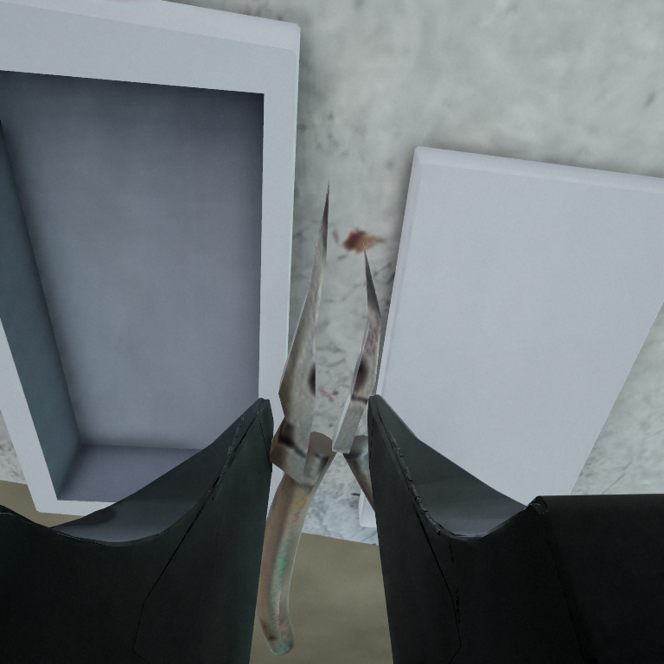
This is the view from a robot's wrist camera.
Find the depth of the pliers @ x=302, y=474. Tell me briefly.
14.4 cm, roughly.
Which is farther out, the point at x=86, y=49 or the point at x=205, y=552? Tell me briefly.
The point at x=86, y=49.
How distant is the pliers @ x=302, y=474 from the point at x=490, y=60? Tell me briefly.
Approximately 12.5 cm.
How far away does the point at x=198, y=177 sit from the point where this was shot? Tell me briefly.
Roughly 17.4 cm.
